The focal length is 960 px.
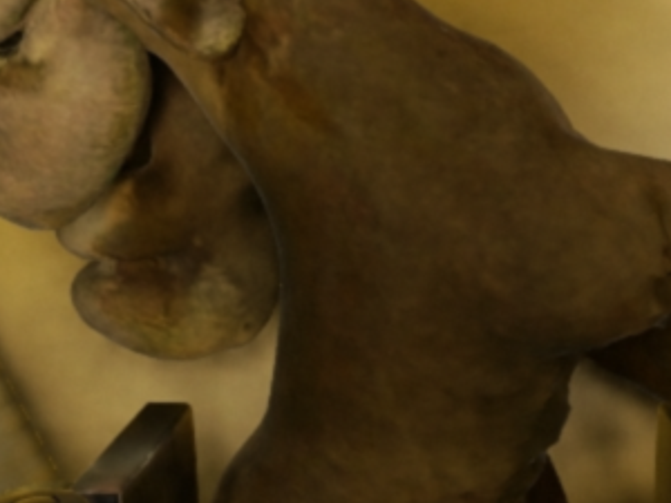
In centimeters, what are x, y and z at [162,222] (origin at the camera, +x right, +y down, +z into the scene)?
(-3.1, -0.5, 17.7)

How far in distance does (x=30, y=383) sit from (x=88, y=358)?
0.050 ft

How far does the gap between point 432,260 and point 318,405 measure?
34 millimetres

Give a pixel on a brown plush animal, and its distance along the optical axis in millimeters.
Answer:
(191,19), 134 millimeters

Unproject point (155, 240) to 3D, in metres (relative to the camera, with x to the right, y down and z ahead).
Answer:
(-0.033, -0.002, 0.178)

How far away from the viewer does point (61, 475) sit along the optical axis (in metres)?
0.22

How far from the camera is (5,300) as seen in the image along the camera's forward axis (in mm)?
214

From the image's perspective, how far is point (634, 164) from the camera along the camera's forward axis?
0.448 ft

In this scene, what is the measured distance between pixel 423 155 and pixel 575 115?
60 mm

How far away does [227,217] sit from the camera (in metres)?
0.18

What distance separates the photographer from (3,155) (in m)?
0.16

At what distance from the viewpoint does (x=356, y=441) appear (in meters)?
0.15

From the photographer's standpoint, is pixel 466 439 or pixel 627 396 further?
pixel 627 396

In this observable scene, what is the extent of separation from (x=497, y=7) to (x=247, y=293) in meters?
0.07

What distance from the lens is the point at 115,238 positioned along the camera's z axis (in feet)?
0.58

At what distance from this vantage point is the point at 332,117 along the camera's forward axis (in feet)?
0.45

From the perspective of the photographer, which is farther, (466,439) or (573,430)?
(573,430)
